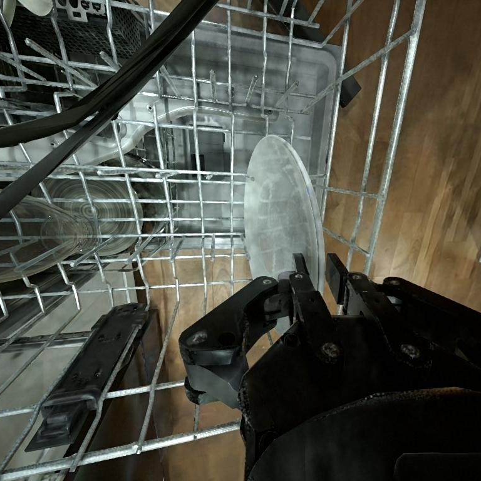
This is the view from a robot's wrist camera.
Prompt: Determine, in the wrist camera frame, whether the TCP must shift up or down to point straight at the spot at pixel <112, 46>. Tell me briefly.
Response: Should be up.

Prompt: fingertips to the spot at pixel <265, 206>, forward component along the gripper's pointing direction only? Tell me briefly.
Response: About 0.100 m along the axis.

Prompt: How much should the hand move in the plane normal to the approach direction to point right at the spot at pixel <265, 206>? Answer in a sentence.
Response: Move 0.042 m left and 0.028 m up.

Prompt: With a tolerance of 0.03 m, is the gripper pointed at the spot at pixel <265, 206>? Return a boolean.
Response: false

